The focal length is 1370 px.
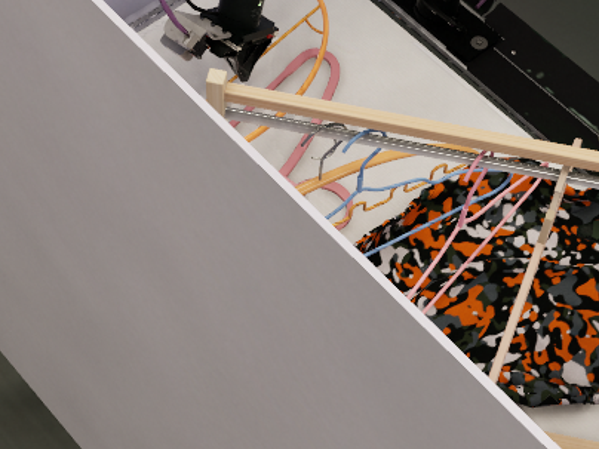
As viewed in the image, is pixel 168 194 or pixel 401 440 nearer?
pixel 401 440

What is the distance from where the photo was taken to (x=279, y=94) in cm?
118.2

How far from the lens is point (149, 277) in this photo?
1052 millimetres

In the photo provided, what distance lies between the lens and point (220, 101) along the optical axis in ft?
3.904

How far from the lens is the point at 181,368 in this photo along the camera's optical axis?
1.127 meters

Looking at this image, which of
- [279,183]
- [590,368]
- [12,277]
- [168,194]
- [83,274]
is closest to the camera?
[279,183]

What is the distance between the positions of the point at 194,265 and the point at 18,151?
0.902ft

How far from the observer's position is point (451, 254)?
5.888 ft

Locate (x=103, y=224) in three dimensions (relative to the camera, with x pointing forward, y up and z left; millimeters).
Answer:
(1069, 0, 153)

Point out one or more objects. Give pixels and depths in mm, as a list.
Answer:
- orange notched hanger (312, 183): 1271 mm

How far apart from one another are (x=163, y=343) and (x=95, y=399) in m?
0.377

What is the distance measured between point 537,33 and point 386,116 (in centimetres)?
89.3

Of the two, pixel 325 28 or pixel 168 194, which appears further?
pixel 325 28

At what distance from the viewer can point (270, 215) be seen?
0.781 meters

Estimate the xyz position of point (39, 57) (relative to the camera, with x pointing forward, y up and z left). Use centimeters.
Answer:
(95.4, 11.7, 18.2)

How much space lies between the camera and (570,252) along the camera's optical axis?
1.799 meters

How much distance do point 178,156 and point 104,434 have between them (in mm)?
770

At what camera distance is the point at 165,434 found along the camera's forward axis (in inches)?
51.70
